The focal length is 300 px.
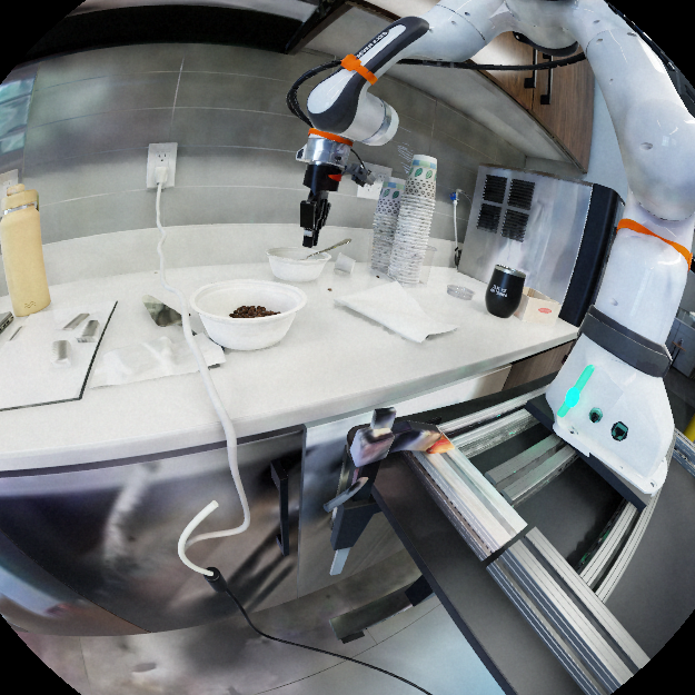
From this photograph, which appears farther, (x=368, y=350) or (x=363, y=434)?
(x=368, y=350)

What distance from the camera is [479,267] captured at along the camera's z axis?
1010 millimetres

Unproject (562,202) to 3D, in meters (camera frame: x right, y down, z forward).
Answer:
(0.659, -0.445, 0.682)

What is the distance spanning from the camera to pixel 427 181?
635mm

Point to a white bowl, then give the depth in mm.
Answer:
[227, 335], 327 mm

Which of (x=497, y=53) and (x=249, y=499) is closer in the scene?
(x=249, y=499)

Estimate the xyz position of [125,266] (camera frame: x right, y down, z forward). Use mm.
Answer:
(-553, -203, 585)

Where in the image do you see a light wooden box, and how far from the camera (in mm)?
(528, 309), 638 mm

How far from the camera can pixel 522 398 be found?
1.151 ft

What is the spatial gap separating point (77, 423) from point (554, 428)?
50.0 cm

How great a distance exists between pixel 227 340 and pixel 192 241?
1.580 feet

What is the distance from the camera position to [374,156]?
2.578ft

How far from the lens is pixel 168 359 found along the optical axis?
0.982 feet

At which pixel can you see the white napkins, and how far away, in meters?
[384,303], 0.539 meters

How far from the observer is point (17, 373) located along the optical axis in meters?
0.208

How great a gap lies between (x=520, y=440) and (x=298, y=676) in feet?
2.919

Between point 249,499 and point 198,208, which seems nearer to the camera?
point 249,499

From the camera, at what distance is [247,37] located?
16.62 inches

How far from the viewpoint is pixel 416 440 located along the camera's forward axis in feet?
0.783

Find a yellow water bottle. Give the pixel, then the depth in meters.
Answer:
(31, 290), 0.330 meters

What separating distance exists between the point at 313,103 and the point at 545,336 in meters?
0.659
